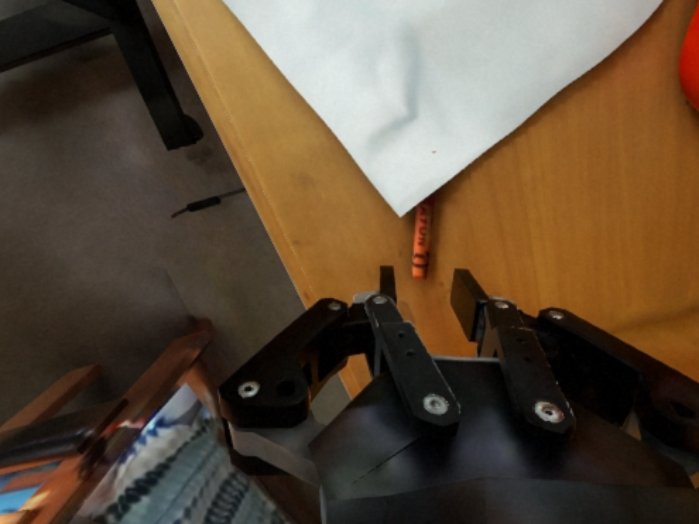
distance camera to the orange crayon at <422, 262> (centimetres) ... 18.5
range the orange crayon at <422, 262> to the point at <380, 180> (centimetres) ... 5.7
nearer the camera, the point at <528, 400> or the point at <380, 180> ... point at <528, 400>
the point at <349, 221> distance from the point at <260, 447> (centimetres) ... 13.1
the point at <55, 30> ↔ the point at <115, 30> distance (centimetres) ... 13.7
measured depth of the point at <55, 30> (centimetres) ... 69.5
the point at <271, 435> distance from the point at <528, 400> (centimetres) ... 6.4
